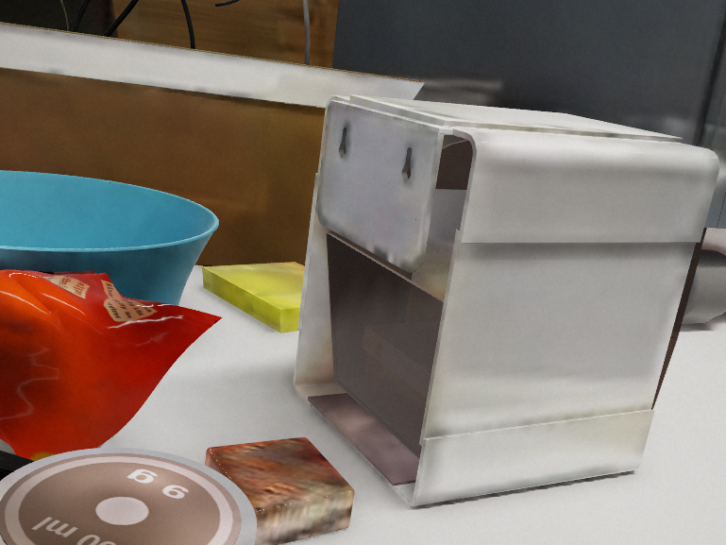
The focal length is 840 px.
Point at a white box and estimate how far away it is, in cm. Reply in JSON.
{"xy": [423, 278], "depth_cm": 41.3}
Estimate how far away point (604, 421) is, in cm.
34.5
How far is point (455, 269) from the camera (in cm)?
28.7
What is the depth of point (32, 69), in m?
0.510
